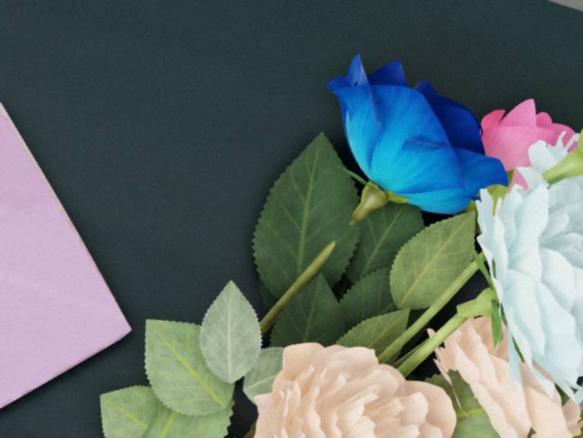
For the pale blue fake peonies at [526, 237] versus the point at [183, 155], the deeper object is the point at [183, 155].
Relative to the camera, the point at [153, 262] sits at a depth of 33.9 inches.
The pale blue fake peonies at [526, 237] and the point at [215, 54] sit about 7.8 inches from each other.
The distance between the camera and the point at [130, 330] comes out to 33.3 inches.
Along the camera's viewing axis, the point at [347, 331] is 32.5 inches out.
The point at [332, 321] lies at roughly 32.5 inches from the camera.
The point at [174, 201] has a depth from the camera of 34.3 inches.
The straight-line distance between the point at [153, 262] and the point at [130, 330] is 1.2 inches.
